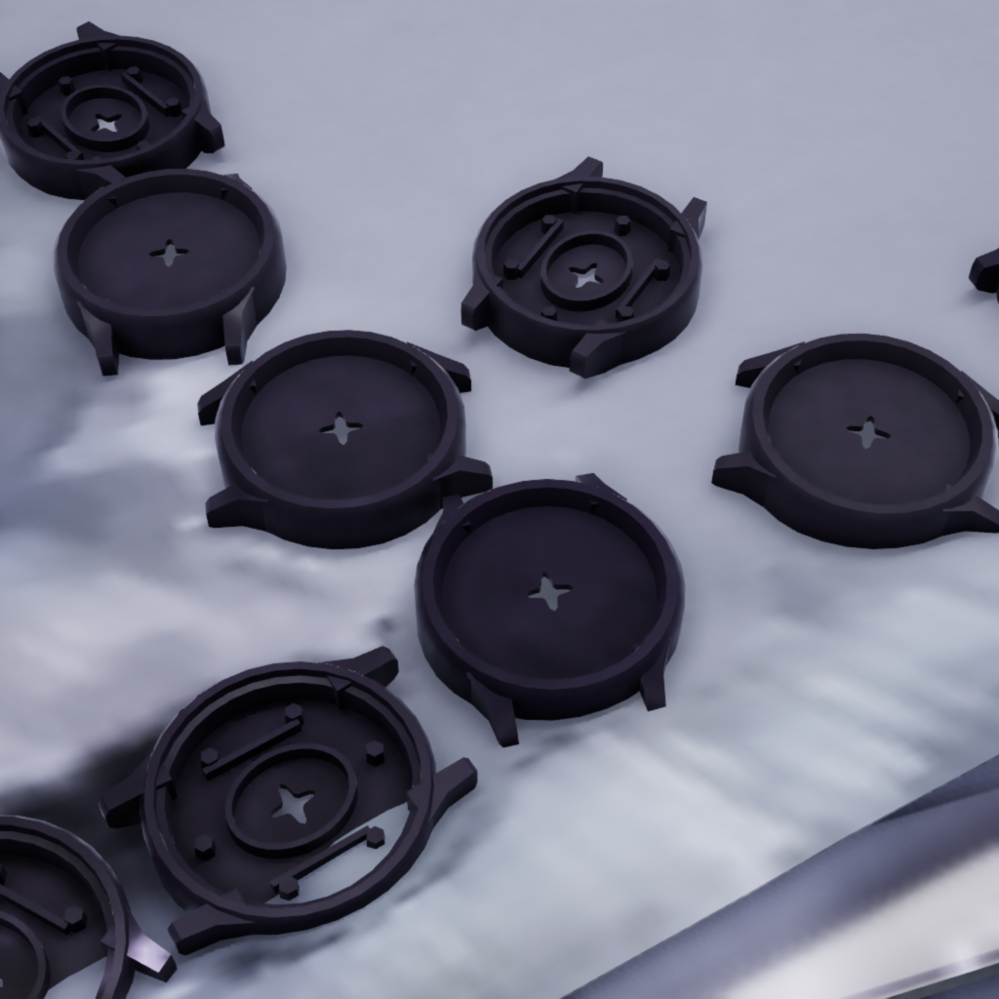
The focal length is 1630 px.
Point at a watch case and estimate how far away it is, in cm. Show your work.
Location: (262, 421)
Opposite edges: (216, 449), (466, 429)
Size in the image = √((466 − 216)² + (449 − 429)²) = 251 px
True size ≈ 4.8 cm
Distance = focal length × true size ÷ size in the image = 1630 × 4.8 ÷ 251 = 31.2 cm
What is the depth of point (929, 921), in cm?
26.7
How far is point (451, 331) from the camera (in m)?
0.343
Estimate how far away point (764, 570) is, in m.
0.304
